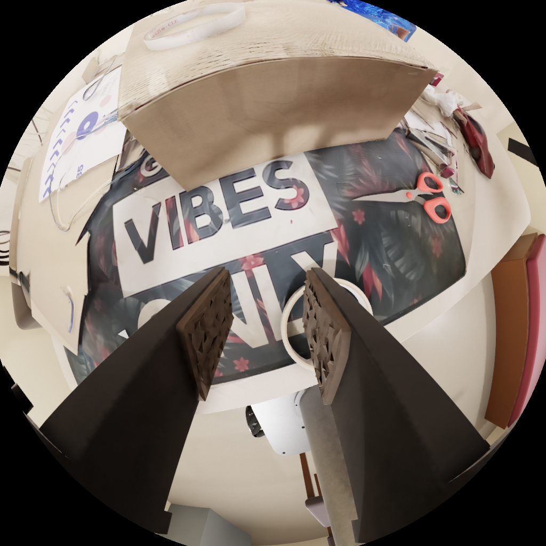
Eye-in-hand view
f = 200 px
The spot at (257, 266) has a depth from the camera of 6.9 in.
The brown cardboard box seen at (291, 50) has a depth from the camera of 2.5 in.
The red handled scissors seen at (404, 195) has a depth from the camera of 7.0 in.
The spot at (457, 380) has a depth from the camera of 34.8 in.
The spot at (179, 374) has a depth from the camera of 1.4 in.
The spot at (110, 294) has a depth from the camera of 6.7 in.
